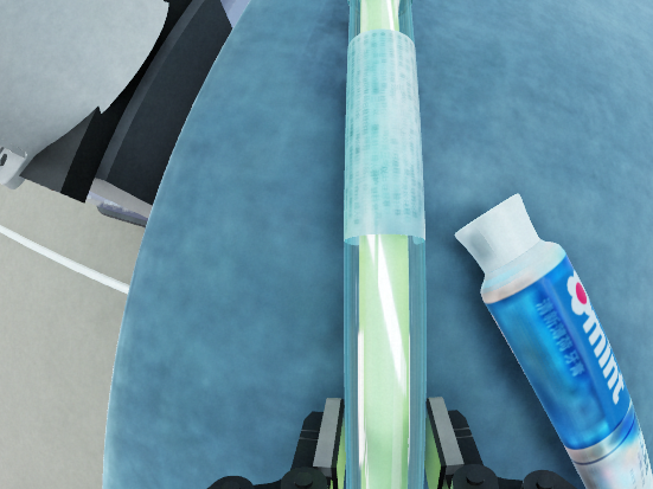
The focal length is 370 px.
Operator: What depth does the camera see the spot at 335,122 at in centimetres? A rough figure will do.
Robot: 16 cm from the camera.
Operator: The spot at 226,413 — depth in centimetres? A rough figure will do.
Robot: Maybe 15 cm.
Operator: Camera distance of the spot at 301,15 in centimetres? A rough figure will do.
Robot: That's 18 cm.
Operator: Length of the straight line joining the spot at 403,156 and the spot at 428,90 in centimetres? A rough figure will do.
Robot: Approximately 7 cm.
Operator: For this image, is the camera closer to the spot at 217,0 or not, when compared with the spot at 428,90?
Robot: no
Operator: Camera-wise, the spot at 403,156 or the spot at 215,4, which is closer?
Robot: Pretty sure it's the spot at 403,156.
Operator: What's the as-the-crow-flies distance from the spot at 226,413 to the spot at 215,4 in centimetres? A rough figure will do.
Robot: It comes to 24 cm.
